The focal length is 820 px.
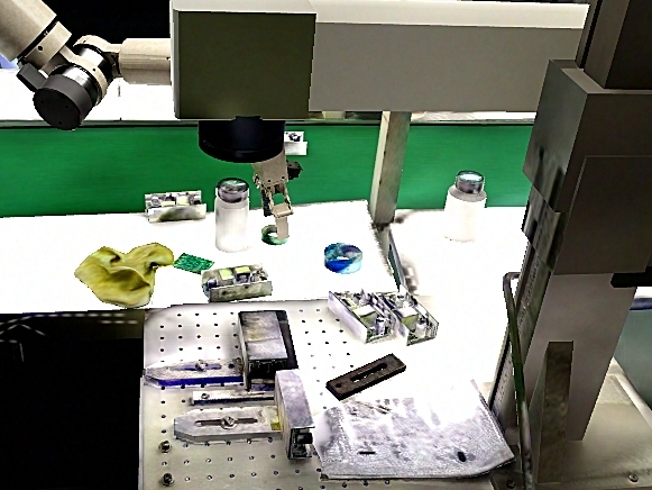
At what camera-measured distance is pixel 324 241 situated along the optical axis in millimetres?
1418

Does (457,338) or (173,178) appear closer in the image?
(457,338)

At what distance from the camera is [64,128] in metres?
1.204

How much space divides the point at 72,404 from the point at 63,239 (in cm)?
85.1

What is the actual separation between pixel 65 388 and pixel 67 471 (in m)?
0.284

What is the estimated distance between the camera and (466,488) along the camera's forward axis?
0.954m

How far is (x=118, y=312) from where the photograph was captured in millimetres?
1209

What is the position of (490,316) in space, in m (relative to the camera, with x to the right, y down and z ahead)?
(0.248, 0.107, 1.242)

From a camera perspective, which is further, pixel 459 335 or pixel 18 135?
pixel 18 135

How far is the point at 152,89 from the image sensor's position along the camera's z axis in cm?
191.5

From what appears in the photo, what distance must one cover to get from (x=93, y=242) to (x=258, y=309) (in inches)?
13.35

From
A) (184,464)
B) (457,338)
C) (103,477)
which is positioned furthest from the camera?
(103,477)

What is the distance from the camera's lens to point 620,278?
2.870 ft

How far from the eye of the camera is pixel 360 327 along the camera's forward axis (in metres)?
1.155

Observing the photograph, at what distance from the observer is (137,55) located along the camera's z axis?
1198 millimetres

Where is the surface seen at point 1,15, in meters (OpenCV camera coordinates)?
(-0.448, -0.317, 1.119)

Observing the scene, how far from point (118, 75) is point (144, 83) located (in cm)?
5.7
